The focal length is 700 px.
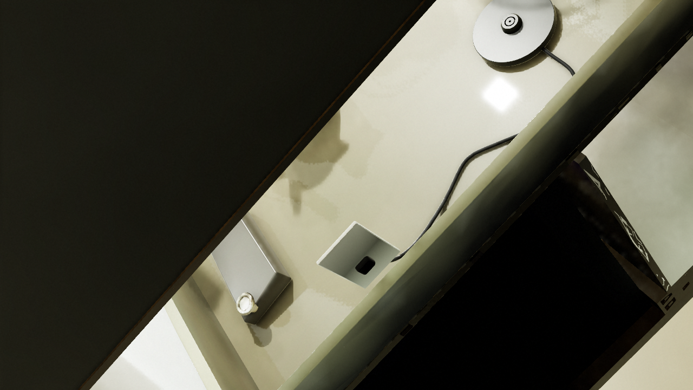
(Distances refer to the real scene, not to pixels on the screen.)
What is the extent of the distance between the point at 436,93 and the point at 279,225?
36.1cm

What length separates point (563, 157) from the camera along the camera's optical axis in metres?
1.013

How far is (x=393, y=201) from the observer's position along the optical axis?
115.0 centimetres

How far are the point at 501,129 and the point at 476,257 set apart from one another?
8.00 inches

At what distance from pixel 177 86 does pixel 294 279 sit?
0.662 meters

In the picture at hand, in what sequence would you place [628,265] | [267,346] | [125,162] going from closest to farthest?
[125,162]
[267,346]
[628,265]

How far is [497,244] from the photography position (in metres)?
1.142

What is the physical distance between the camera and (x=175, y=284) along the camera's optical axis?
716mm

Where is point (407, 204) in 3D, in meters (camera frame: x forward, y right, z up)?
(1.133, 0.098, -0.015)

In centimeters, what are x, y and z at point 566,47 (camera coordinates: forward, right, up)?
(108.2, 33.9, 22.6)

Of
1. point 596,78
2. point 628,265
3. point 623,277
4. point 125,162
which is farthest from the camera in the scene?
point 628,265

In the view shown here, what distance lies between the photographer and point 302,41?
62.4 centimetres

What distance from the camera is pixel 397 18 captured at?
66.7 centimetres

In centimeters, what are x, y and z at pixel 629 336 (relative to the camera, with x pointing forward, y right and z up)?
(174.9, 70.4, -35.2)

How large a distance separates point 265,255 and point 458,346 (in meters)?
0.404

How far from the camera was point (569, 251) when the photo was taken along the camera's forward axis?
1.300 metres

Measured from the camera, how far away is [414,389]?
51.91 inches

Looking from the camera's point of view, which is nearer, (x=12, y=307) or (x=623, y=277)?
(x=12, y=307)

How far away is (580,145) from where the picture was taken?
3.335 feet

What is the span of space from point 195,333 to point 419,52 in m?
0.614

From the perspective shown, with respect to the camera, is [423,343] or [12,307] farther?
[423,343]

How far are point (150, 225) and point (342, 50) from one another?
0.242m

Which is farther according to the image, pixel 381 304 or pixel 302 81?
pixel 381 304
